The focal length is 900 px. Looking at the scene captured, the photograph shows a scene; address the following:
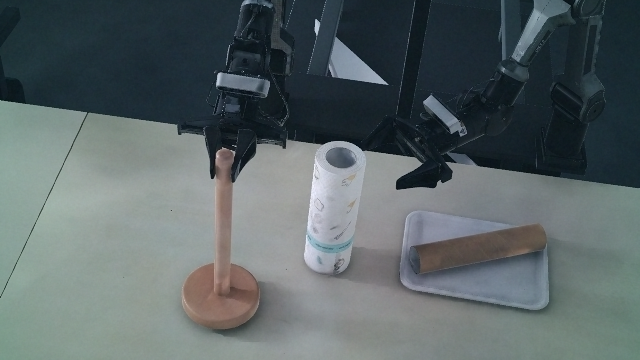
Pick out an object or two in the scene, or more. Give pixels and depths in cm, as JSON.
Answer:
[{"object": "brown wooden holder", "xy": [234, 293], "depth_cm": 149.5}, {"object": "white paper towel roll", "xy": [325, 224], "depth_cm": 149.3}, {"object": "brown cardboard tube", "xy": [439, 253], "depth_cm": 157.0}]

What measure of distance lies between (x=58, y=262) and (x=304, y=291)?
42.8 centimetres

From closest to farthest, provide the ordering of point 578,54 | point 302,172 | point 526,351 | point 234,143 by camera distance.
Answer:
point 234,143, point 526,351, point 578,54, point 302,172

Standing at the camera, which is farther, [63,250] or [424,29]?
[424,29]

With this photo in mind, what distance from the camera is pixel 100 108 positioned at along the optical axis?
3054 mm

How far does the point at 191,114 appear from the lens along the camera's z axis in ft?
10.057

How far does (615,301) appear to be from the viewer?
62.34 inches

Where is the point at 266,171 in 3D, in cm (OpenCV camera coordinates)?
(-10.5, -1.7, 176.7)

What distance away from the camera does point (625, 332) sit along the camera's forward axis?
60.38 inches

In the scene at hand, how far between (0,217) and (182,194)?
0.328 metres

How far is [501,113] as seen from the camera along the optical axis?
1.559m

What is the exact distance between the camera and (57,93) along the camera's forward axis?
309.7 centimetres

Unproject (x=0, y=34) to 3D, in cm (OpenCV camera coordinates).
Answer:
(-89.5, -40.8, 252.8)

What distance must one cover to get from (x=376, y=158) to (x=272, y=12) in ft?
1.542

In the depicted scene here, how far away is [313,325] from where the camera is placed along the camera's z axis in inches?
58.94

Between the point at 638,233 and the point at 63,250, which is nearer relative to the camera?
the point at 63,250

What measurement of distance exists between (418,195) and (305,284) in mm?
323

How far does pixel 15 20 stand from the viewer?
261.5 cm
